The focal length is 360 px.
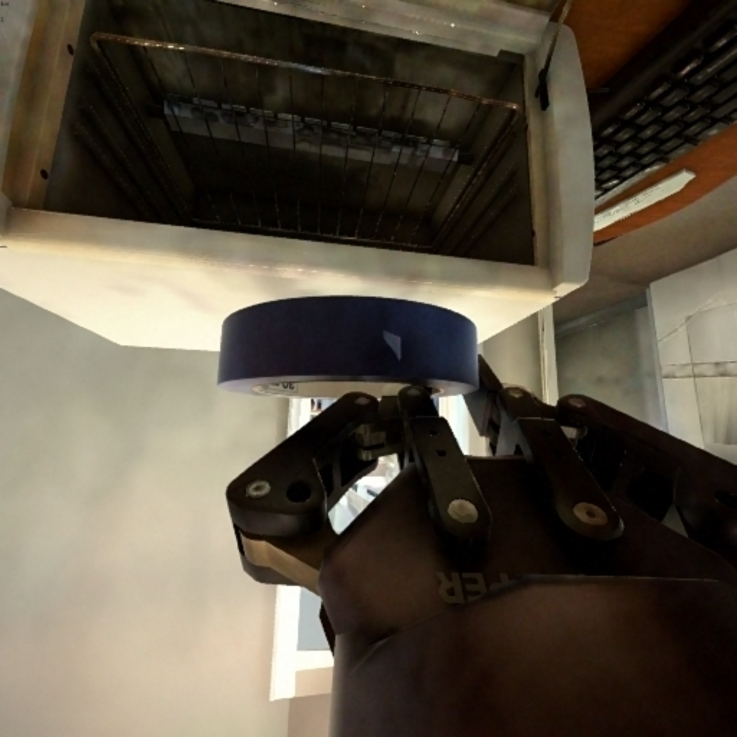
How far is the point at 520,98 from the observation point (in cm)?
24.6

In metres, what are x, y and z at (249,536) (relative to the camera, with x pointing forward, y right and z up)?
(0.083, -0.027, -0.039)

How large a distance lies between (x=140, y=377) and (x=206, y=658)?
1.207m

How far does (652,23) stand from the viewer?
0.818ft

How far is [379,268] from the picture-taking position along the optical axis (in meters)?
0.191

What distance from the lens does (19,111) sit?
172mm

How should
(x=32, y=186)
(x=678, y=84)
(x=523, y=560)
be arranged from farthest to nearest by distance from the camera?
(x=678, y=84), (x=32, y=186), (x=523, y=560)

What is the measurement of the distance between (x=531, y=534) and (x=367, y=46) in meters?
0.306

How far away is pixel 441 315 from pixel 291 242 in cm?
10.4

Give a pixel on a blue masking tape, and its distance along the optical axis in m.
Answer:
[393,346], 0.098 m

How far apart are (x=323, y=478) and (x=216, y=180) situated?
38.5 centimetres

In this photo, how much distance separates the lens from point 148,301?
9.41 inches

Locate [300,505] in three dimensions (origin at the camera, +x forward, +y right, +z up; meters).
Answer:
(0.080, -0.015, -0.031)

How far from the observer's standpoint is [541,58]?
0.750 feet

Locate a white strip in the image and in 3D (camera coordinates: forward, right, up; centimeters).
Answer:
[651, 197], at (41.8, 32.8, 19.8)

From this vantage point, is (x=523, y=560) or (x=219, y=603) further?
(x=219, y=603)

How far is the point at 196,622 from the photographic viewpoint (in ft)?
4.897

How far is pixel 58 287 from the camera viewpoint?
0.219m

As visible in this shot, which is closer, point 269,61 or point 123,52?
point 269,61
